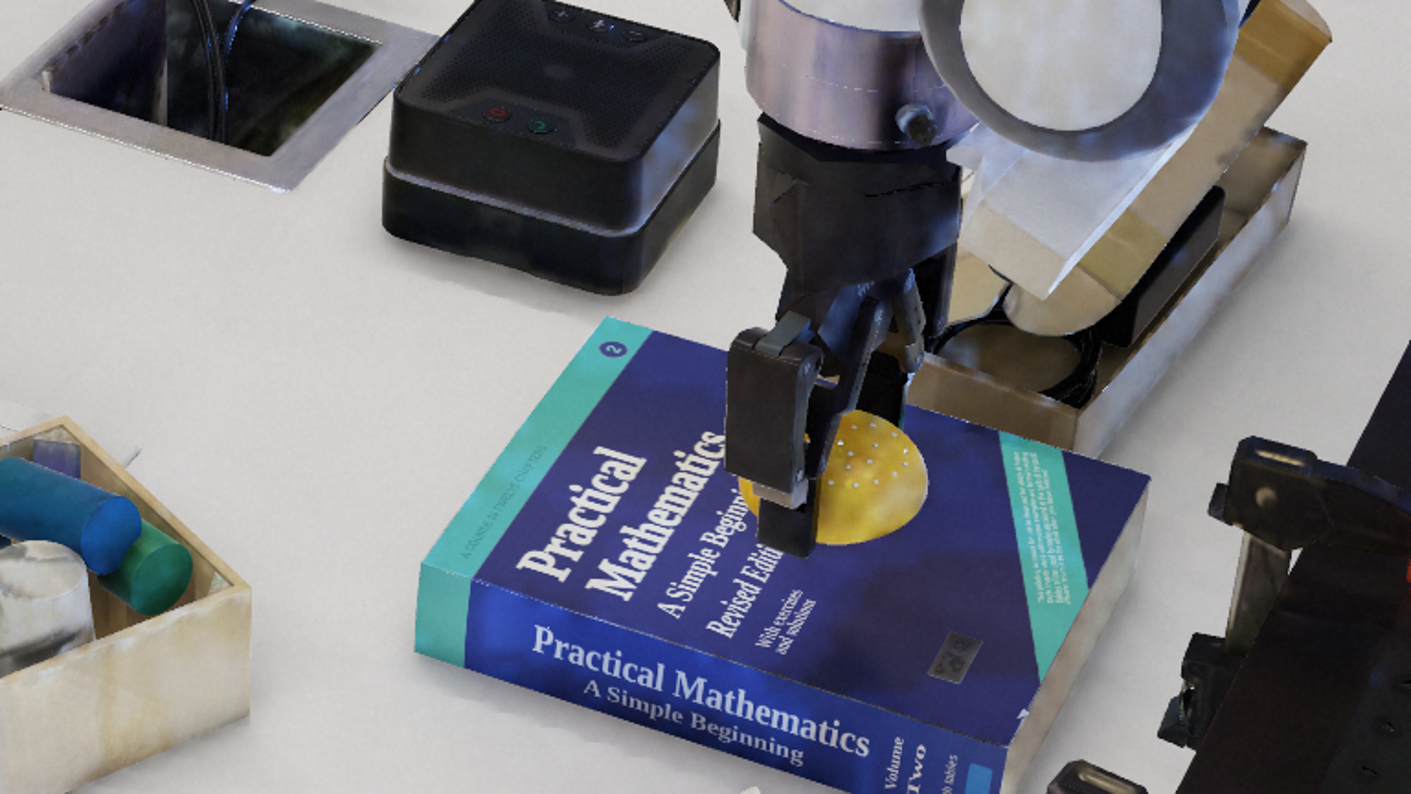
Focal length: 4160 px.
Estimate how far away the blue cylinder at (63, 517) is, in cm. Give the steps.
Physical span ~ 2.6 cm
Opposite edges: (54, 541), (78, 480)
Apparent span = sqrt((78 - 54)**2 + (541 - 480)**2) = 66 px
Depth = focal length * physical span / apparent span = 4160 * 2.6 / 66 = 163.9 cm
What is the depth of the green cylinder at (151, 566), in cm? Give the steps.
Physical span ~ 2.9 cm
Opposite edges: (127, 604), (170, 538)
Apparent span = sqrt((170 - 127)**2 + (604 - 538)**2) = 79 px
Depth = focal length * physical span / apparent span = 4160 * 2.9 / 79 = 152.7 cm
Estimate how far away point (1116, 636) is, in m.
1.66
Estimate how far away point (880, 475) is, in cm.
152.7
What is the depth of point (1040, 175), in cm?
140.8
